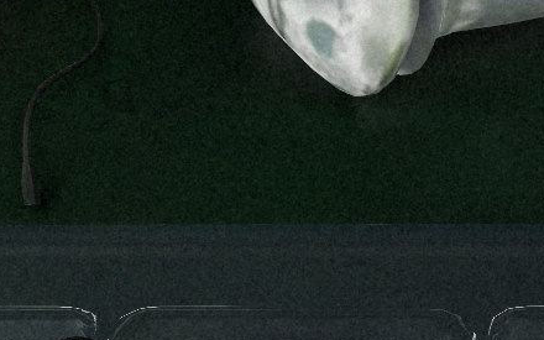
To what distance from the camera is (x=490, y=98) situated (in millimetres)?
161

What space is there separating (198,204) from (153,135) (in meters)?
0.037

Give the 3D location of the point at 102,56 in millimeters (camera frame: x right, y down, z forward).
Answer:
(-67, -43, 199)

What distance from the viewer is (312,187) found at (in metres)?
0.147

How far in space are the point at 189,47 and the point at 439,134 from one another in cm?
11.0

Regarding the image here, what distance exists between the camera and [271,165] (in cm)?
15.5

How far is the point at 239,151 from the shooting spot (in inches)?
6.31

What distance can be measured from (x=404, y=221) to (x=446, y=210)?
1.5 centimetres

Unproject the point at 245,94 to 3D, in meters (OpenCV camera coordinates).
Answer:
(-0.008, -0.027, 0.177)

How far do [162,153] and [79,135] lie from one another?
33mm

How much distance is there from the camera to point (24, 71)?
198 millimetres

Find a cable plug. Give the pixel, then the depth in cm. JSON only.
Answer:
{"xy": [31, 195], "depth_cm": 15.3}

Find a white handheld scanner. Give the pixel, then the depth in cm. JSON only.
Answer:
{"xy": [359, 11], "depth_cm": 13.8}

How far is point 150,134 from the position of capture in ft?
0.559

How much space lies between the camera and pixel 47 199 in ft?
0.518

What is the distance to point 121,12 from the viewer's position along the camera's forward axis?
0.704 feet
